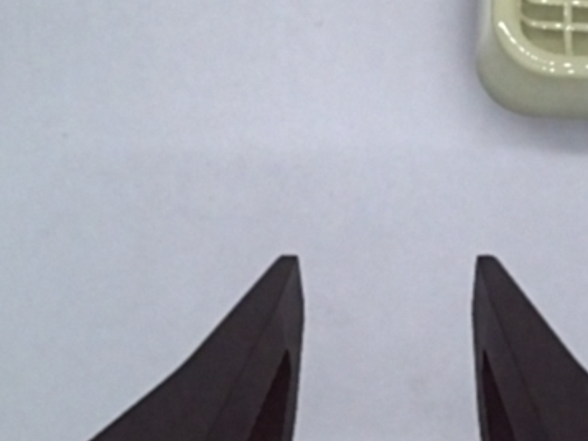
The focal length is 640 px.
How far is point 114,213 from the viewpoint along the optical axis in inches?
8.91

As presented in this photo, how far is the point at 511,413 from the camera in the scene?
2.96 inches

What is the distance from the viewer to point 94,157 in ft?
0.758

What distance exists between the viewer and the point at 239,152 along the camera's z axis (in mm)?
223

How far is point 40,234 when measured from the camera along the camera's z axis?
0.752ft

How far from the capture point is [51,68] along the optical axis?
240 mm

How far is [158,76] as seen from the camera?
0.764 feet
